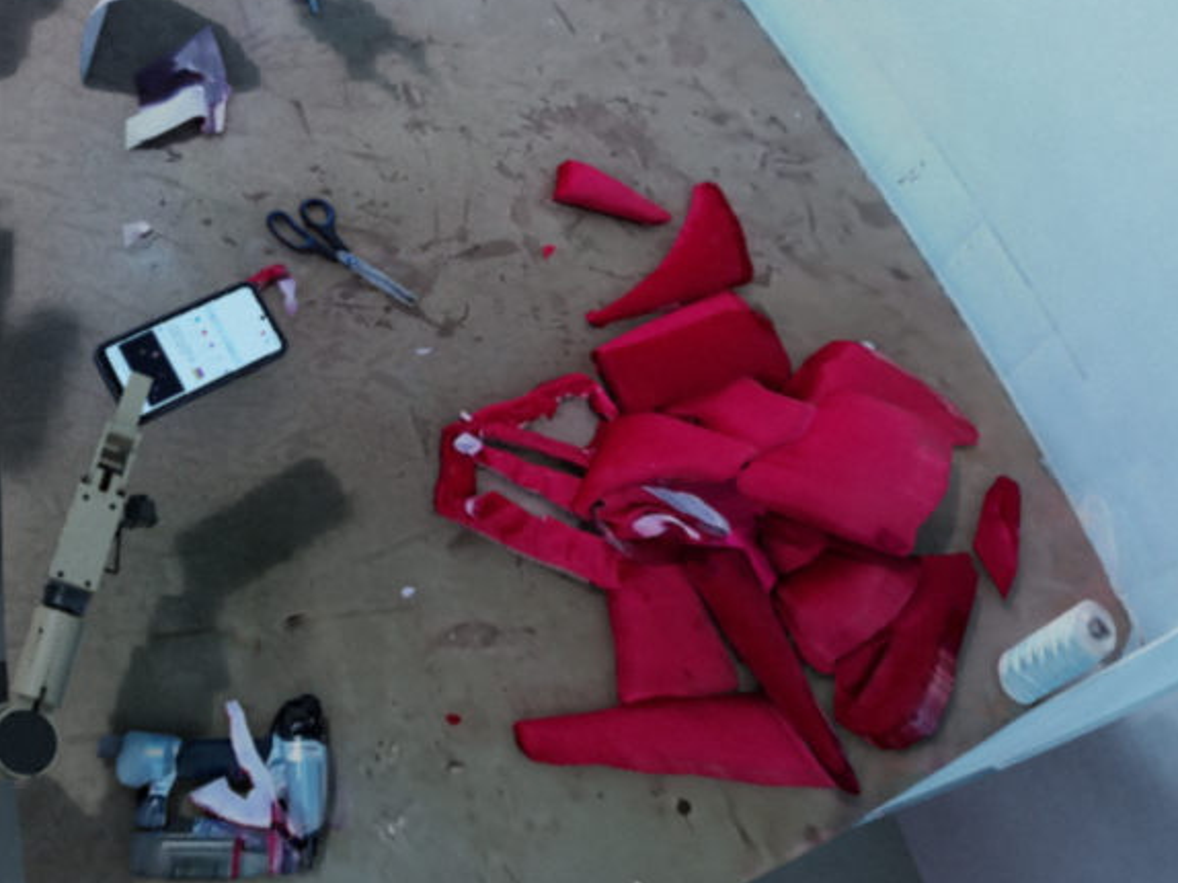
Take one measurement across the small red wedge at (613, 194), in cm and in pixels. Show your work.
True span ≈ 15.6 cm
Edge pixels: (556, 179), (662, 207)
Span in pixels = sqrt((662 - 556)^2 + (207 - 179)^2) = 110 px
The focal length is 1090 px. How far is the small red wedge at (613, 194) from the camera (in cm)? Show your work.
Depth = focal length * true span / span in pixels = 1090 * 15.6 / 110 = 154.6 cm
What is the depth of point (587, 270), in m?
1.41
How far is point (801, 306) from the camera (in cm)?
146.4
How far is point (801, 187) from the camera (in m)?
1.59
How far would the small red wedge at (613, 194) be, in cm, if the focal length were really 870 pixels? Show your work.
Depth = focal length * true span / span in pixels = 870 * 15.6 / 110 = 123.4 cm
